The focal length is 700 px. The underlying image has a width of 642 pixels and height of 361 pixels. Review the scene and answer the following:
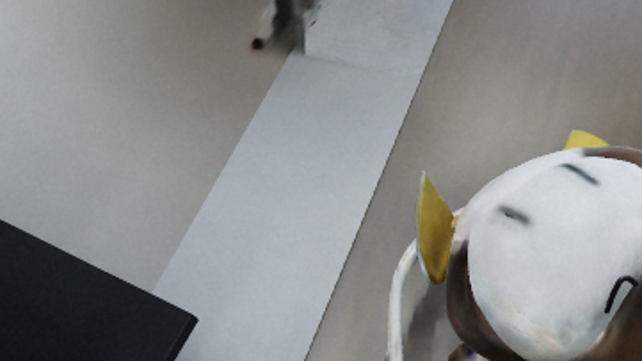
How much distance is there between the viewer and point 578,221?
0.275ft

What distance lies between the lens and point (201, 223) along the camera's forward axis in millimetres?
1050

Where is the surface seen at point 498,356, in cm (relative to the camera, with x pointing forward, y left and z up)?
(10.1, -2.6, -2.6)

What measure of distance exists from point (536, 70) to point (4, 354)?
0.84 m

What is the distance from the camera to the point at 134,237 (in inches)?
42.41

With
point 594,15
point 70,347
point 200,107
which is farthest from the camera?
point 200,107

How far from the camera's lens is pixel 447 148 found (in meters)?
0.14

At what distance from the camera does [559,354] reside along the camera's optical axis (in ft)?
0.29

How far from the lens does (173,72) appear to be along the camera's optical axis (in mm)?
1236

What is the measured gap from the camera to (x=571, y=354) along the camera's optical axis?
87 millimetres

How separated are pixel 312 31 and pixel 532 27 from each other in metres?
1.05

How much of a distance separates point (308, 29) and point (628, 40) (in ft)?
3.51

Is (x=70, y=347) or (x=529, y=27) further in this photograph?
(x=70, y=347)

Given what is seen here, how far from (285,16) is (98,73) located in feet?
1.20

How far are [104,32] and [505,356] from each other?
136.2 centimetres

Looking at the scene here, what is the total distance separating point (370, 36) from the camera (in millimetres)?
1130

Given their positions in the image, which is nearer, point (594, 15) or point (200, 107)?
point (594, 15)

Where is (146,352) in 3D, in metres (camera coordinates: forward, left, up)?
(0.777, 0.191, -0.189)

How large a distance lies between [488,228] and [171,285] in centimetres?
95.9

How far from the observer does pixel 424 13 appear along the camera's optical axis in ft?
3.67

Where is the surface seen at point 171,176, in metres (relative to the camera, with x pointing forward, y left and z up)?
(1.114, 0.235, 0.006)

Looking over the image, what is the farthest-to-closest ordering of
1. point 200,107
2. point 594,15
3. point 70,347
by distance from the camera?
point 200,107
point 70,347
point 594,15
